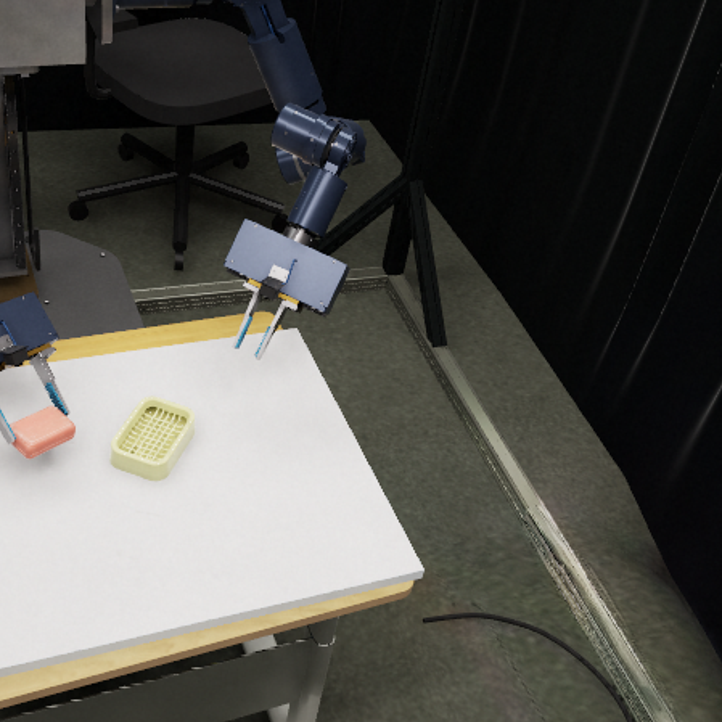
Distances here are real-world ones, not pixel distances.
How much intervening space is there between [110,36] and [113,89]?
1190 mm

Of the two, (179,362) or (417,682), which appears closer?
(179,362)

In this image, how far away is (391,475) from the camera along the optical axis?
93.34 inches

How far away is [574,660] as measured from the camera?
2.076 meters

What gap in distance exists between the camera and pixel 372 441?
8.013 feet

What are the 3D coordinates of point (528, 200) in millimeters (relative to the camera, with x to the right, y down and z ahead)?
(454, -437, 2792)

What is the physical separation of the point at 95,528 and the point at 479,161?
1974mm

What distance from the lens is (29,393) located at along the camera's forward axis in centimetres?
148.9

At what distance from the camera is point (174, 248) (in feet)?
9.122

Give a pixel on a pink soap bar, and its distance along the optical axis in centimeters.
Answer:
[41, 423], 133.6 centimeters

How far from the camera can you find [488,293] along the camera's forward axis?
116.55 inches

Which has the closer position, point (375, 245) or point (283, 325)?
point (283, 325)

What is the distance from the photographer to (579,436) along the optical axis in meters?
2.567

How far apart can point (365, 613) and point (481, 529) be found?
0.360 metres

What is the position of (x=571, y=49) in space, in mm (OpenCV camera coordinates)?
(521, -772, 2538)

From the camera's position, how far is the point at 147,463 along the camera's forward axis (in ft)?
4.538

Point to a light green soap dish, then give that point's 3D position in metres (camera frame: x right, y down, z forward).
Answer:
(155, 470), at (-0.281, 0.149, 1.389)

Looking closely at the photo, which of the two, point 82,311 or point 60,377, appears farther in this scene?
point 82,311

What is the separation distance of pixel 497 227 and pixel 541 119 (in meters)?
0.356
